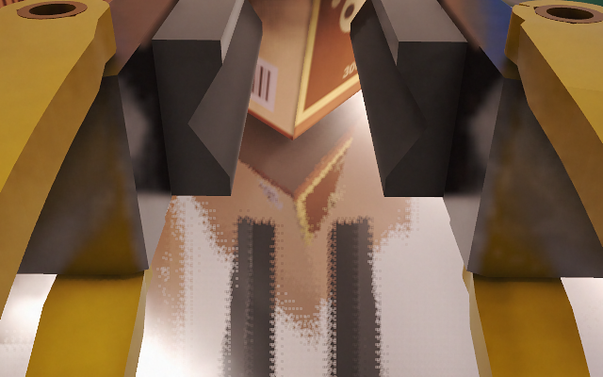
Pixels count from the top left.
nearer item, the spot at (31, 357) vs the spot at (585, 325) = The spot at (31, 357)
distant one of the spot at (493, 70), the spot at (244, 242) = The spot at (244, 242)
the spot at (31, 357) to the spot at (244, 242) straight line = 92 millimeters
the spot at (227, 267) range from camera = 142 millimeters
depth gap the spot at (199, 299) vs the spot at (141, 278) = 73 millimeters
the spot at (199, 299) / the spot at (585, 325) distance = 88 millimeters
